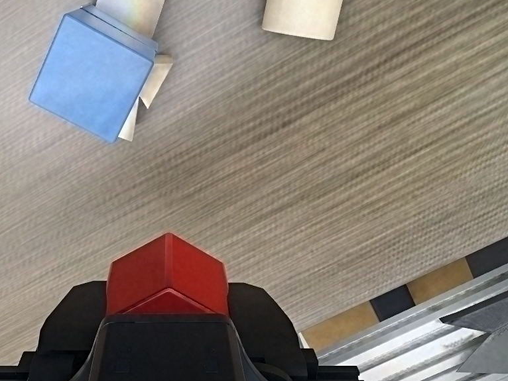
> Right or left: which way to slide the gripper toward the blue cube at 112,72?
Left
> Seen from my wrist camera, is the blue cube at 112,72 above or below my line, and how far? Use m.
Up 0.074 meters
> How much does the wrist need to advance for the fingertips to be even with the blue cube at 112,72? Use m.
Roughly 0.020 meters
